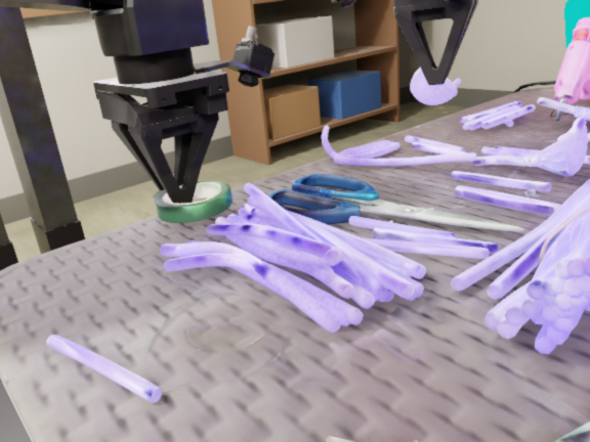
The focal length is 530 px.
Quick one: depth of the blue handled scissors @ [320, 199]?
Answer: 393mm
Depth estimate for the purple pipe cleaner petal @ [351, 158], please.
Answer: 494mm
How far away does the pink hot glue gun @ [581, 82] sit from the point where this was shot?
Answer: 554mm
Report the point-to-point distance between the blue handled scissors @ [320, 199] and the pink hot glue gun @ [581, 82].
Answer: 341mm
Could you estimate how far the green tape roll @ [169, 211] is from the camera?
Answer: 385mm
